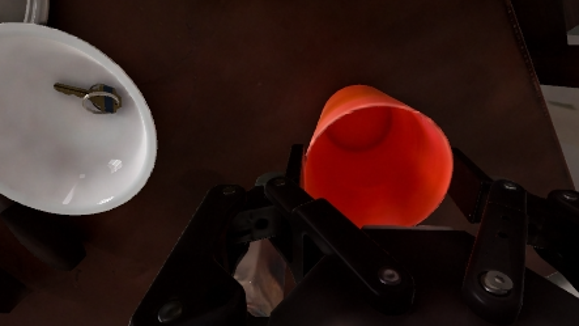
- left or right of the gripper, the brass key at (x=107, y=102)?
- Left
- How far should the end effector advance along its axis to be level with the white bowl at (x=15, y=71), in millimetres?
- Roughly 49 mm
- If I want the fingers aimed exactly at the white bowl at (x=15, y=71), how do I shift them without going forward, in millimetres?
- Left 241 mm, then up 38 mm
- Going 30 mm along the direction the fingers point: short of the brass key at (x=107, y=102) still? Return a boolean.
- True
- up or down in the picture so the gripper points at the brass key at (x=107, y=102)
- Up
